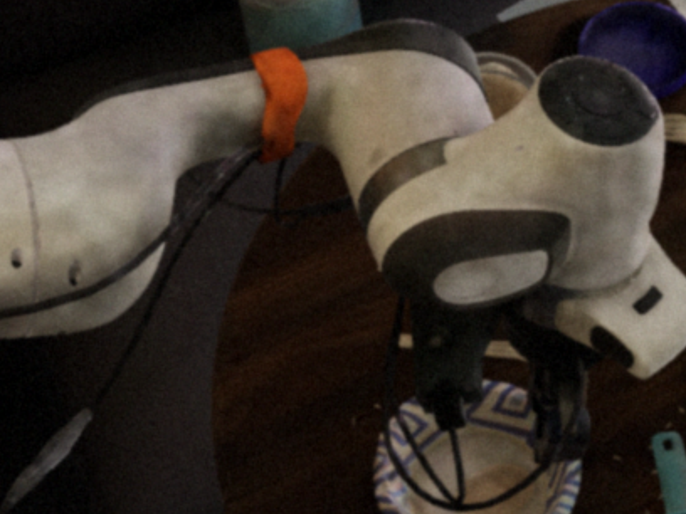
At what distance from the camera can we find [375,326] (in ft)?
6.210

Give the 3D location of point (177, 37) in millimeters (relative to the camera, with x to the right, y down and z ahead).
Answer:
(-200, -265, 3009)

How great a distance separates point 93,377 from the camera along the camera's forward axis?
2735 millimetres

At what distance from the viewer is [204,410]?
2699 mm

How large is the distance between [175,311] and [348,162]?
1330 millimetres

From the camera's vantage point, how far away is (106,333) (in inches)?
108.96

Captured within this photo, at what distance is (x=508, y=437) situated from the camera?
182.1 centimetres

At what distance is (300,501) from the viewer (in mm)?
1809

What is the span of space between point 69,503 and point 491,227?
5.725 ft

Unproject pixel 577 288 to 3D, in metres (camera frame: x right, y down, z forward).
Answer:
(0.140, 0.019, 1.492)

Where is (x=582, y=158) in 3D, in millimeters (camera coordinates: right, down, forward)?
(134, -55, 1400)

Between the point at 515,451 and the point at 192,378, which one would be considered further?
the point at 192,378

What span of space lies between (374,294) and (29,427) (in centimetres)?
131.6

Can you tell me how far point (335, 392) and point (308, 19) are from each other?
974mm

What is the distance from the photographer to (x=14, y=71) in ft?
9.802

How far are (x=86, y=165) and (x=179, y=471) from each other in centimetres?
134.3

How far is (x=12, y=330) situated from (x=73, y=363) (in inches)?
55.63

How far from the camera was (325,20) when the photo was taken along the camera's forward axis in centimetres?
277.7

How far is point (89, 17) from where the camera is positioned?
2.958 meters
